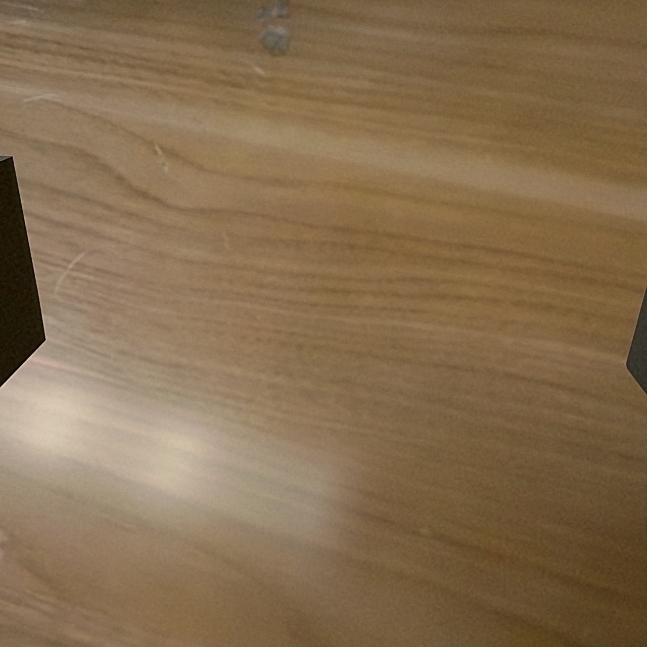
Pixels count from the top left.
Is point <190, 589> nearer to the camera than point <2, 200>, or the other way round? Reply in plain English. Should be point <2, 200>.
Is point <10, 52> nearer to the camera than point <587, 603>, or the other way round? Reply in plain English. Should be point <587, 603>.
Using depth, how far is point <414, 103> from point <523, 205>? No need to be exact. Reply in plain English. They're about 6 centimetres apart.
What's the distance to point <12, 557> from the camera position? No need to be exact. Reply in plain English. Looks like 23 centimetres.
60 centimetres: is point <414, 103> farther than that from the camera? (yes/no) No
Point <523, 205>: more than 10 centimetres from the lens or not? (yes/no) Yes
